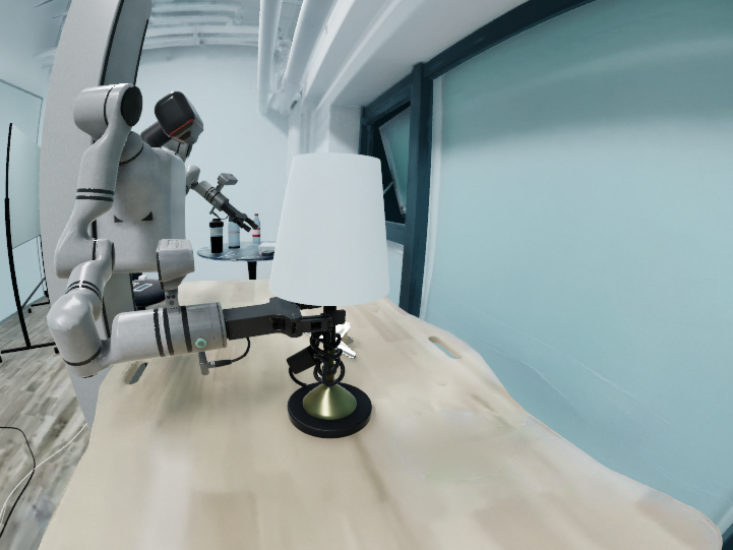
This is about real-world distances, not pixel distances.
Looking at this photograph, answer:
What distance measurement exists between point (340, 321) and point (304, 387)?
0.595ft

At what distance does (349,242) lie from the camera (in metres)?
0.345

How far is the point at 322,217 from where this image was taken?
13.32 inches

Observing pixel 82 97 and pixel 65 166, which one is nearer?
pixel 82 97

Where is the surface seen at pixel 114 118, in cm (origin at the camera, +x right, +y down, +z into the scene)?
(-39.0, -24.0, 34.4)

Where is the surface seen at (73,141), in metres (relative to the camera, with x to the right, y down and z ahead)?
(-0.611, -0.275, 0.426)

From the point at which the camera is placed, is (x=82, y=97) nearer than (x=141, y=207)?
Yes

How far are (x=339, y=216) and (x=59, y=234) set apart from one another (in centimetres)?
64.0

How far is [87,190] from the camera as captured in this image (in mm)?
346

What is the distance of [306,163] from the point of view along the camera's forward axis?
1.123 ft

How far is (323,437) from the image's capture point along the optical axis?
410 millimetres

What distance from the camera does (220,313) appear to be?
0.334 metres

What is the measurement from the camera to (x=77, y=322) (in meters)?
0.230

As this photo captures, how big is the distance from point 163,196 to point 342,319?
45.6cm

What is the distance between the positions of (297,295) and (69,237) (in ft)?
1.269

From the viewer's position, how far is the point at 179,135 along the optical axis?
553 millimetres

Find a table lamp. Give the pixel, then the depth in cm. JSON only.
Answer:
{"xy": [328, 216], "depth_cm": 33.8}

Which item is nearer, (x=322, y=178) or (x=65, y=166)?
(x=322, y=178)
